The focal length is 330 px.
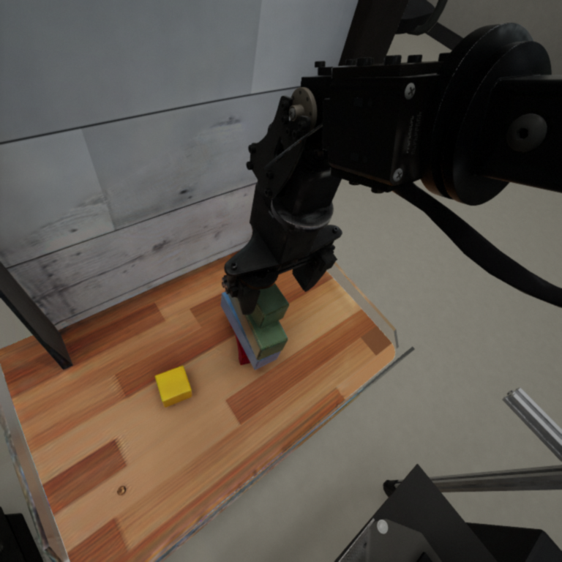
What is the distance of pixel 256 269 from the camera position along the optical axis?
234 mm

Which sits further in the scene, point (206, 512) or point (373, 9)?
point (206, 512)

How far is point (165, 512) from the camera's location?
0.30 meters

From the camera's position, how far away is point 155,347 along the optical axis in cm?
38.2

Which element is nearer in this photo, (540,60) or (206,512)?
(540,60)

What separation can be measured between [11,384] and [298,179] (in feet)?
1.18

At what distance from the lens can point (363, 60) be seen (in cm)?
10.0

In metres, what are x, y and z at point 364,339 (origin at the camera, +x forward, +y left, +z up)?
(0.442, -0.112, -0.078)

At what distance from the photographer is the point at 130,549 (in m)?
0.28

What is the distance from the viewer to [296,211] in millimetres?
197

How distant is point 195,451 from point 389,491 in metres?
0.68

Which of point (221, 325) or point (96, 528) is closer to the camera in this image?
point (96, 528)

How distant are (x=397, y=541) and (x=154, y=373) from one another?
28.2 centimetres

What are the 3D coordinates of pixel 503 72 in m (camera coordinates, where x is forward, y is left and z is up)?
(0.088, -0.059, 0.056)

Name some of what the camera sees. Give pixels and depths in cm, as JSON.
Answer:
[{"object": "green block", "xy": [273, 333], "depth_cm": 32.4}, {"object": "blue block", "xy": [230, 317], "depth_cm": 37.0}]

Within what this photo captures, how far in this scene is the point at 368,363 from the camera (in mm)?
424

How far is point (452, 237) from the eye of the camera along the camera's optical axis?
0.470 feet

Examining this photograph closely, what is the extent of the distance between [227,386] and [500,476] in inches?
17.75
